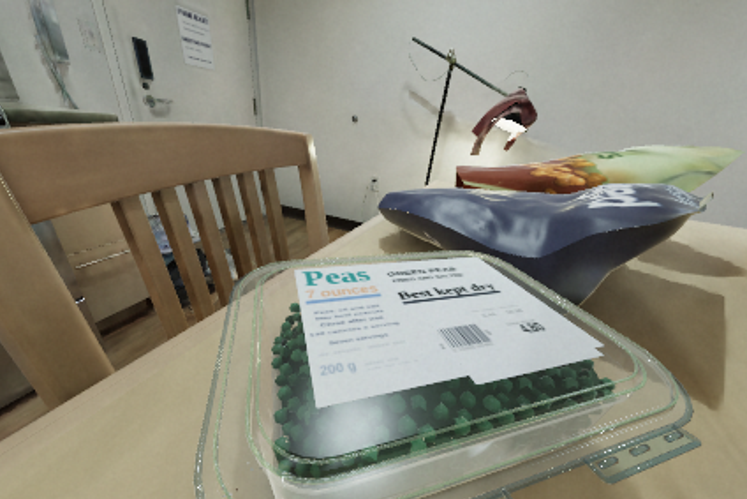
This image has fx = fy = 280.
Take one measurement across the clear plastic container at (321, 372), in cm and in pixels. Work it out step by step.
Real size: about 17.9 cm
Edge pixels: (211, 379), (676, 379)
Size in pixels = 676 - 211 = 465 px
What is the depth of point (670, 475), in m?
0.12
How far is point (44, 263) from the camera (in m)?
0.18
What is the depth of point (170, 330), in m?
0.31
